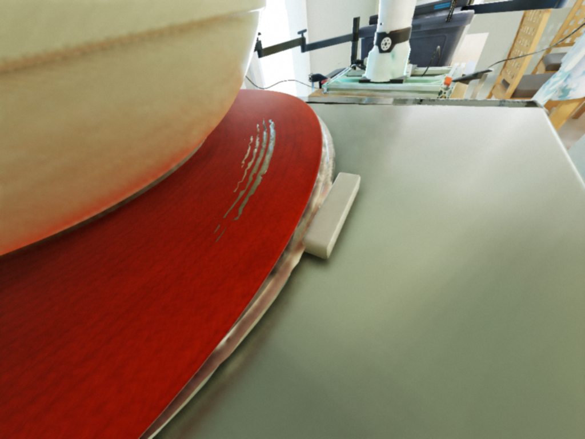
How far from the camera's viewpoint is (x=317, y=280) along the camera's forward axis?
7.0cm

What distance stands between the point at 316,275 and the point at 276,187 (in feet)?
0.138

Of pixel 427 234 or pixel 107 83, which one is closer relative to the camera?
pixel 107 83

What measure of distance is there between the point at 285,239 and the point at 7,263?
13.4 centimetres

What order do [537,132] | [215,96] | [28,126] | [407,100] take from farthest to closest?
[407,100] → [537,132] → [215,96] → [28,126]

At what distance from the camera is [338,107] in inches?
7.04

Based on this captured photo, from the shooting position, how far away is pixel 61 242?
0.091 m

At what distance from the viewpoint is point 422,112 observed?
0.474ft

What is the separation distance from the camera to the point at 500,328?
0.052 metres

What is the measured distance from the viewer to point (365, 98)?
0.195 meters

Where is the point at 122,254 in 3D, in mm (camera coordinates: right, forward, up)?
(-72, 78, -15)

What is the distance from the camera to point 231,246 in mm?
67

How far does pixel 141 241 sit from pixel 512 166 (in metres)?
0.181

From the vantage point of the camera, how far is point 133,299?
0.201 feet

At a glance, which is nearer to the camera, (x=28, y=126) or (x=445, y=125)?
(x=28, y=126)

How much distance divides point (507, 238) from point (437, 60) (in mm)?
1139

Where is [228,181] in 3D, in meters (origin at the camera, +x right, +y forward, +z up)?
(-0.035, 0.100, 0.021)
